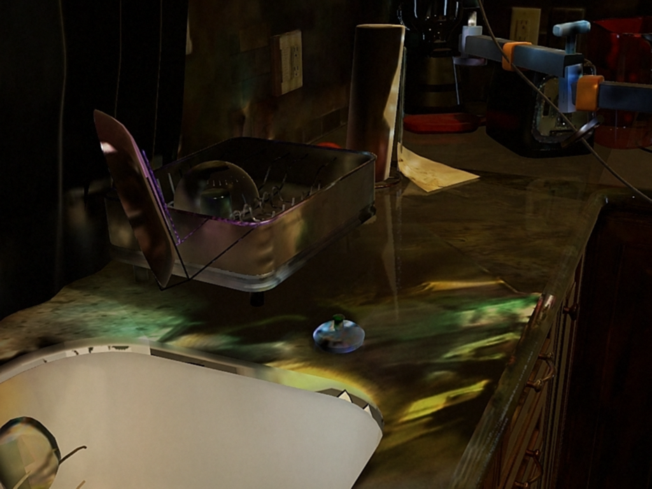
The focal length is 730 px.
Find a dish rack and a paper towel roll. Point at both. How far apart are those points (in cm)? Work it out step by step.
Dish rack: at (259, 267), depth ~ 86.1 cm
Paper towel roll: at (379, 114), depth ~ 129.3 cm
Offset in the image plane ~ 31.0 cm
Depth offset = 129.3 - 86.1 = 43.2 cm
Distance = sqrt(offset in the image plane**2 + depth offset**2) = sqrt(31.0**2 + 43.2**2) = 53.2 cm
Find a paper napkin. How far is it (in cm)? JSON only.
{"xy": [423, 172], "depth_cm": 140.3}
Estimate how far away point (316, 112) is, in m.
1.641
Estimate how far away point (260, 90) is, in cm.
140.4
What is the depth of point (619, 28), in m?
1.608
